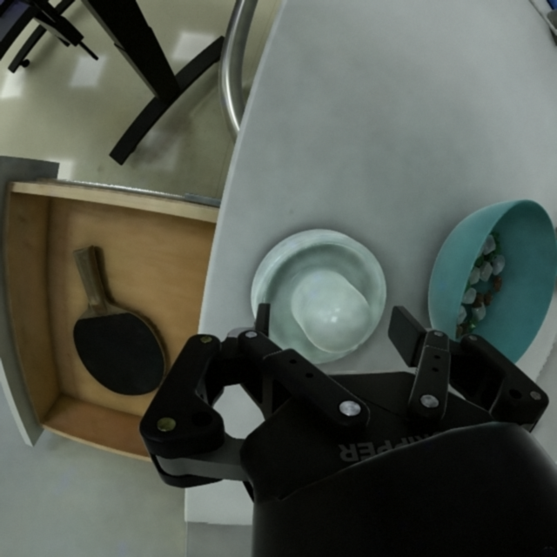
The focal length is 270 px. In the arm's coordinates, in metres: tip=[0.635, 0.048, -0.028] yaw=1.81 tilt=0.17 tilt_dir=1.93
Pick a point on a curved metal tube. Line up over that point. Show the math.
Curved metal tube: pixel (230, 77)
Spot straight below the gripper: (312, 291)
Error right in the image ≈ -0.070 m
Error up in the image ≈ 0.196 m
Image right, in the arm's axes = (cos(yaw), sin(yaw)) = (cos(1.81), sin(1.81)) = (-0.237, 0.972)
Image up, in the arm's axes = (-sin(yaw), cos(yaw)) = (-0.972, -0.237)
Move = error right × image right + error up × image up = -0.070 × (-0.237, 0.972) + 0.196 × (-0.972, -0.237) = (-0.174, -0.114) m
Goal = tip + move = (0.635, 0.048) + (-0.174, -0.114) = (0.461, -0.066) m
Distance to move = √((-0.174)² + (-0.114)²) = 0.208 m
Lined up before moving (within 0.02 m)? 0.208 ≥ 0.02, so no
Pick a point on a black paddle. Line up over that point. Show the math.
Black paddle: pixel (115, 359)
Spot straight below the gripper: (312, 291)
Error right in the image ≈ -0.253 m
Error up in the image ≈ -0.162 m
Image right, in the arm's axes = (cos(yaw), sin(yaw)) = (cos(1.81), sin(1.81)) = (-0.237, 0.972)
Image up, in the arm's axes = (-sin(yaw), cos(yaw)) = (-0.972, -0.237)
Move = error right × image right + error up × image up = -0.253 × (-0.237, 0.972) + (-0.162) × (-0.972, -0.237) = (0.217, -0.208) m
Goal = tip + move = (0.635, 0.048) + (0.217, -0.208) = (0.852, -0.160) m
Distance to move = √(0.217² + (-0.208)²) = 0.301 m
Lined up before moving (within 0.02 m)? 0.301 ≥ 0.02, so no
